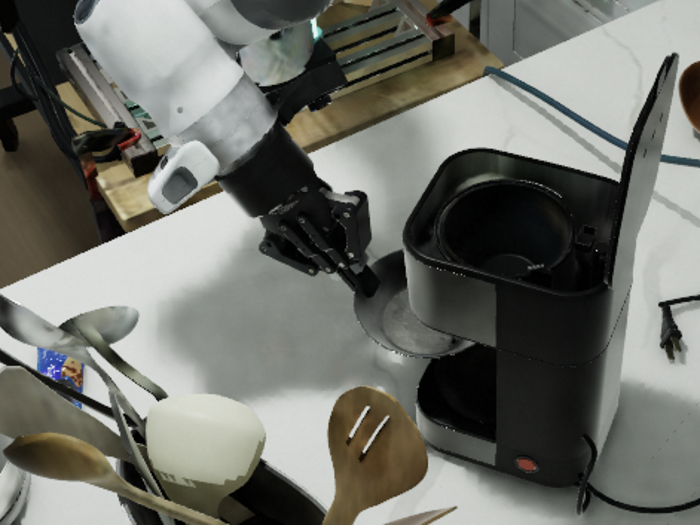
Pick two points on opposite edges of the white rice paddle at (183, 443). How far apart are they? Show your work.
True size ≈ 8.9 cm
Edge pixels: (145, 429), (254, 470)
Size in the image = sqrt((254 - 145)^2 + (470 - 429)^2) = 116 px
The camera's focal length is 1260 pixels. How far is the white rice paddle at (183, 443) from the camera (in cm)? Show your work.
Distance from the camera = focal length * true size / size in the image = 1260 * 8.9 / 116 = 96.7 cm
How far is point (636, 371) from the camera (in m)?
1.207
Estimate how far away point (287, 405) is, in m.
1.191
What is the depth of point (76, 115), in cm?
175.4
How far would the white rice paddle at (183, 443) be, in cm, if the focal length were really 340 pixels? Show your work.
Distance from the camera = focal length * true size / size in the image = 340 * 8.9 / 116 = 26.1 cm
